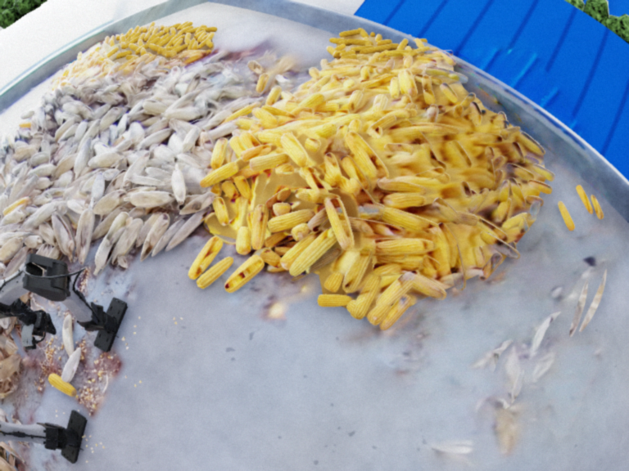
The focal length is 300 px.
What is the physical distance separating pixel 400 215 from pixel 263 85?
3.703 feet

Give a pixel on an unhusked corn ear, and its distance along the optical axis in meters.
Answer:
[67,329], 0.831 meters

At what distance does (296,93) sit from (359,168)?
76.2 cm

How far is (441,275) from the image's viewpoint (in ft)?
3.29

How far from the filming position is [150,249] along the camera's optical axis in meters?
1.04

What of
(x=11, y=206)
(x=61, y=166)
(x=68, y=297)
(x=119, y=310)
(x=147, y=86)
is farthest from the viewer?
(x=147, y=86)

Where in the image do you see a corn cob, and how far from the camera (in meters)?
[224, 218], 1.098 meters

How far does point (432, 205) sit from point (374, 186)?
0.23m

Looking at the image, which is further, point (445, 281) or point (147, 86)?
point (147, 86)

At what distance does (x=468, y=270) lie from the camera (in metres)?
1.02

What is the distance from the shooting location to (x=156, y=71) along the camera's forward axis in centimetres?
163.3

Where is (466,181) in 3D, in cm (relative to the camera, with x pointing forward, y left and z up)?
(117.3, -64.8, 22.9)

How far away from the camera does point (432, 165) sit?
3.707ft

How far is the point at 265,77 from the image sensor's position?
159.0 cm

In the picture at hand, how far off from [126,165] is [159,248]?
550 millimetres

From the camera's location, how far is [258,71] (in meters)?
1.60

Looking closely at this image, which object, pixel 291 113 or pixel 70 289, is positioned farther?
pixel 291 113

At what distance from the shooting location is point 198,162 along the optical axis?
1281mm

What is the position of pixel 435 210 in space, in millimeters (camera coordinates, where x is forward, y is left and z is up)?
(1046, -440, 91)
